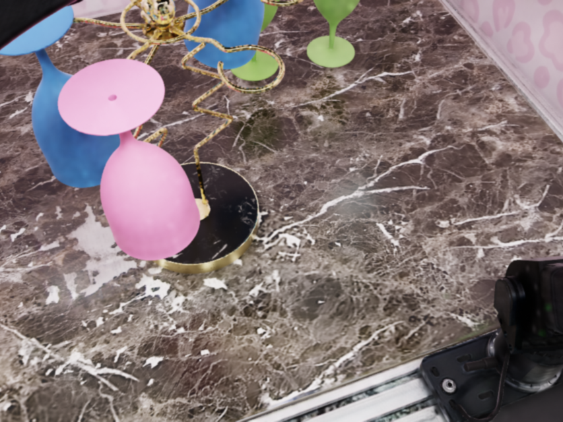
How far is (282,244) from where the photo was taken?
2.307 feet

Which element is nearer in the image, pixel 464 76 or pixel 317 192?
pixel 317 192

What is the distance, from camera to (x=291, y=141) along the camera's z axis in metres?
0.800

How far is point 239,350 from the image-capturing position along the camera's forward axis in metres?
0.625

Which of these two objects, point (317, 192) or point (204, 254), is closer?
point (204, 254)

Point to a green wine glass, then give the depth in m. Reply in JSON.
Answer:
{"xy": [335, 47], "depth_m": 0.908}

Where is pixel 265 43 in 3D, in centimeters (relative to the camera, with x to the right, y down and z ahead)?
(-2.5, -26.6, 92.0)

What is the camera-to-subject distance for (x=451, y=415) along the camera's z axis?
56.3 centimetres

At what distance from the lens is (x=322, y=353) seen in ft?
2.049

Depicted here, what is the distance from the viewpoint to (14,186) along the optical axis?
0.750 m

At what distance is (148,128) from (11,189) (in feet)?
0.644

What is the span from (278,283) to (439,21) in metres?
0.553

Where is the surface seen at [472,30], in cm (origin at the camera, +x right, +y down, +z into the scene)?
(31.9, -30.2, 97.9)

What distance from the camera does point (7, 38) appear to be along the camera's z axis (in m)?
0.260

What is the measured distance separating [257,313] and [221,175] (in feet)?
0.622

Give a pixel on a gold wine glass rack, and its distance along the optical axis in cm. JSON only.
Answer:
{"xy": [233, 215], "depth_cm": 70.2}

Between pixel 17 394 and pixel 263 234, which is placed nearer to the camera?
pixel 17 394

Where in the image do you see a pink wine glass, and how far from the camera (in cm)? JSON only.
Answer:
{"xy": [145, 223], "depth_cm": 48.1}

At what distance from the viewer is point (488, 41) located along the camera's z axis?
0.995m

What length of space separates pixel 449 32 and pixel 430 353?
1.798 ft
